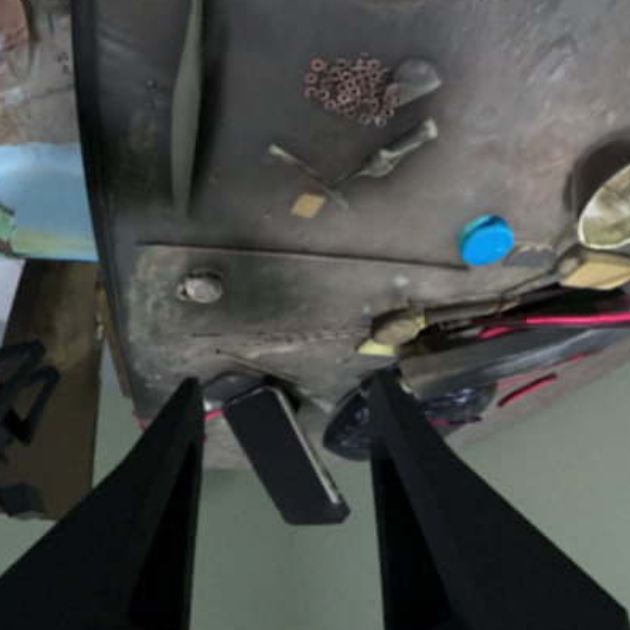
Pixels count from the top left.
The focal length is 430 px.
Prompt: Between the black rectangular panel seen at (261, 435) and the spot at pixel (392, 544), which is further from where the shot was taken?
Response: The black rectangular panel seen at (261, 435)

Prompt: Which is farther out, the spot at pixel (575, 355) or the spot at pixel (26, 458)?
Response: The spot at pixel (26, 458)

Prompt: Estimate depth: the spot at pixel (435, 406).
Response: 38.0cm

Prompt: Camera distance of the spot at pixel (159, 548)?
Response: 8.3cm

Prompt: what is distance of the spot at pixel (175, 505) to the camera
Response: 8.8cm

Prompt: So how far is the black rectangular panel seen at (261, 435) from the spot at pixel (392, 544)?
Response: 30.1cm

